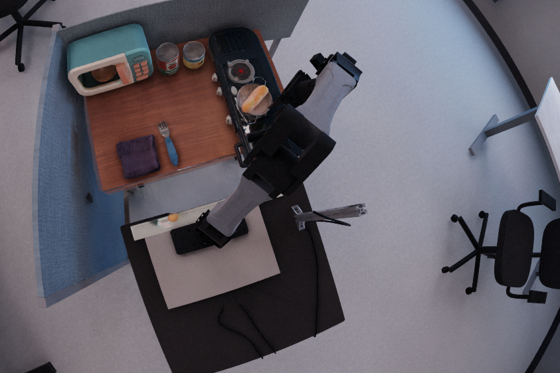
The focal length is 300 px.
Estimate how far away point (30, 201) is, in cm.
135.6
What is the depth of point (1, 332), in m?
1.14
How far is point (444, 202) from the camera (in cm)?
172.5
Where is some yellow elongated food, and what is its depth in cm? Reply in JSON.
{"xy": [254, 99], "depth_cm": 77.5}
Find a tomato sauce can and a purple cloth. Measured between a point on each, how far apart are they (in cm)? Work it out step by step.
Tomato sauce can: pixel (169, 60), depth ≈ 79.1 cm
Purple cloth: pixel (141, 149), depth ≈ 78.4 cm
Gap across the image ≈ 25.7 cm
Depth gap = 79.1 − 78.4 = 0.7 cm
Total distance = √(gap across the image² + depth gap²) = √(25.7² + 0.7²) = 25.7 cm
